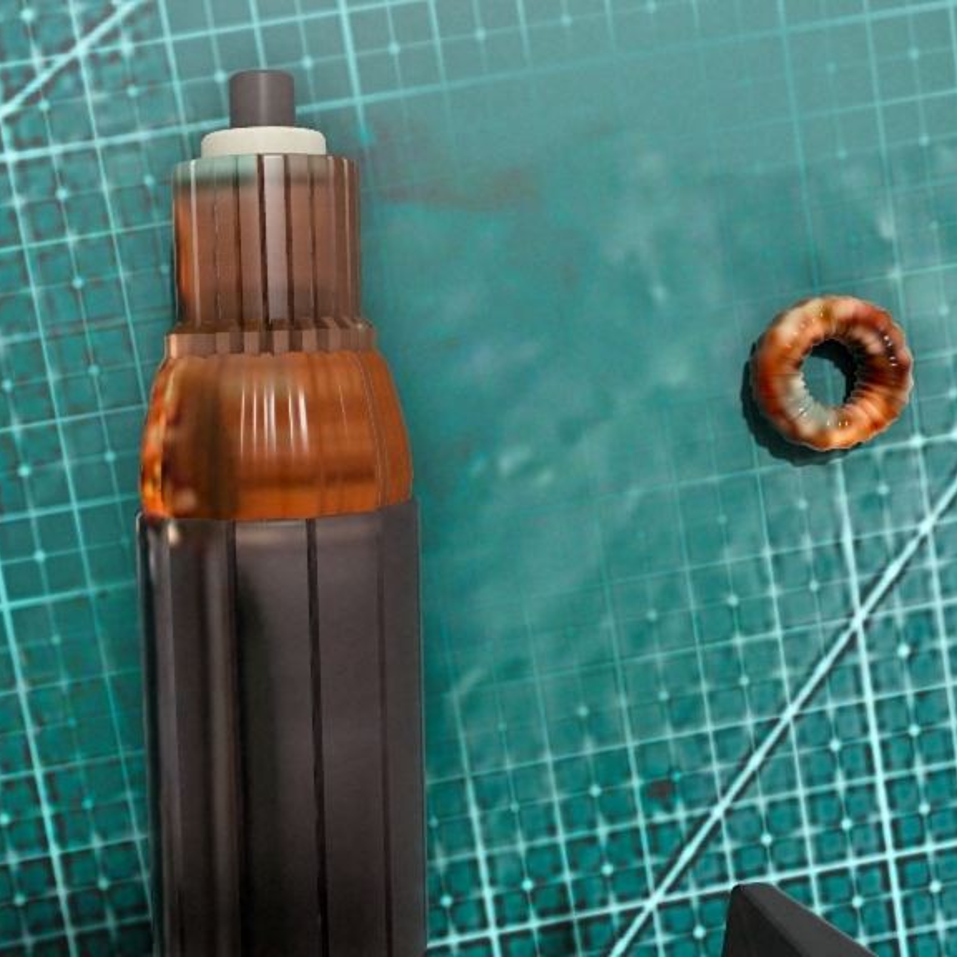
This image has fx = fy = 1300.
The sideways correction needed to align the end effector with point x=75, y=911 is 3 centimeters left.
The gripper-frame move from the fingertips to the small copper wire coil seen at x=804, y=328 is 5 centimeters right, 4 centimeters up and 5 centimeters forward.
Straight-line range from the fingertips to the motor armature seen at x=266, y=740: 2 centimeters.
Lining the jaws up with point x=524, y=17 requires a translation of 2 centimeters right and 7 centimeters up.
With the gripper as reference, point x=168, y=688 sits to the left.
To point straight at point x=168, y=688, the robot's hand shifts in its camera picture up.
From the lens, point x=524, y=17 is about 15 centimeters away.
